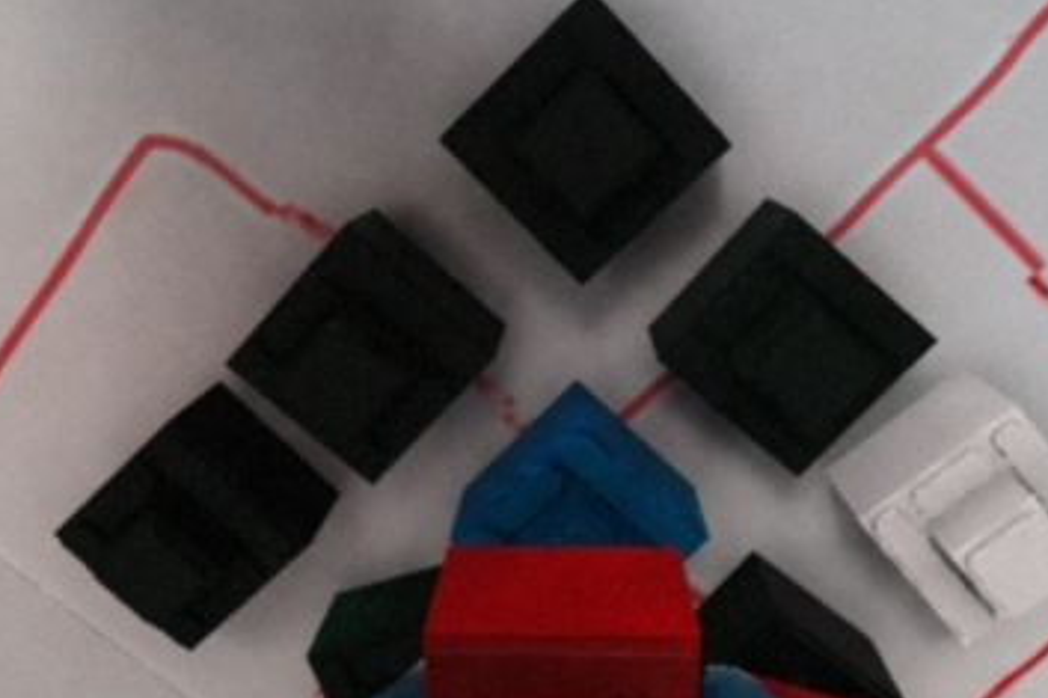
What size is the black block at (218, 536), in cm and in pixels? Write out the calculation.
Real size ≈ 3.1 cm
Opposite edges: (136, 454), (266, 584)
Size in pixels = √((266 - 136)² + (584 - 454)²) = 184 px
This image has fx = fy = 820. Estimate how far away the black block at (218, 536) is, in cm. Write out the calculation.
Distance from the camera = focal length · real size / size in pixels = 820 · 3.1 / 184 = 13.8 cm
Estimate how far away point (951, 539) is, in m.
0.131
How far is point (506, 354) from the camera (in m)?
0.153
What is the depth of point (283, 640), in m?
0.169
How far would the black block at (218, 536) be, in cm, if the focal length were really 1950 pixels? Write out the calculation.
Distance from the camera = focal length · real size / size in pixels = 1950 · 3.1 / 184 = 32.9 cm
